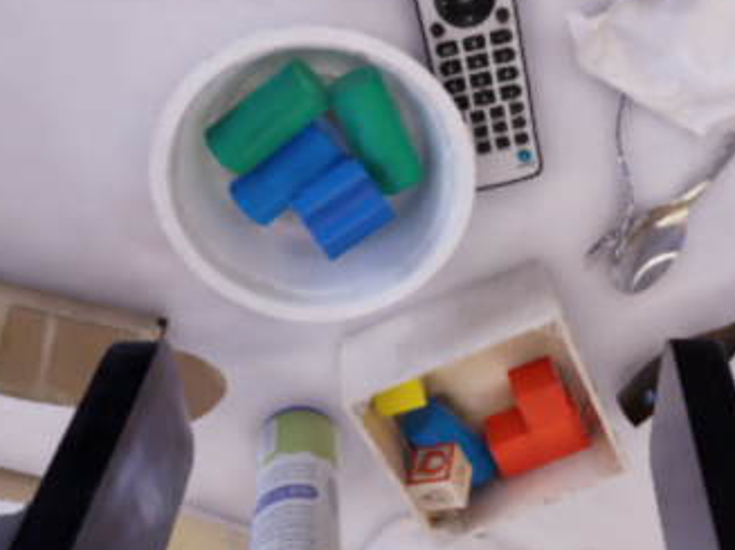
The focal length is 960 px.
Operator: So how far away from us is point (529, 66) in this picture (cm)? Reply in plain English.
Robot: From where the picture was taken, point (529, 66) is about 50.8 cm away.
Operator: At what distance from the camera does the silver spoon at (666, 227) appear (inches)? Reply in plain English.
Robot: From the viewpoint of this photo, the silver spoon at (666, 227) is 21.9 in away.
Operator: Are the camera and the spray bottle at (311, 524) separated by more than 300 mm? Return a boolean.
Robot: true
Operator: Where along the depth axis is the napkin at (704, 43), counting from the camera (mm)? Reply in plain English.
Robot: The napkin at (704, 43) sits 464 mm from the camera.
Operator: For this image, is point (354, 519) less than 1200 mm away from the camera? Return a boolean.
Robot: true
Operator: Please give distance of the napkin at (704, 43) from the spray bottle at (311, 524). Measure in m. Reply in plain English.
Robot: Straight-line distance, the napkin at (704, 43) to the spray bottle at (311, 524): 0.323 m.
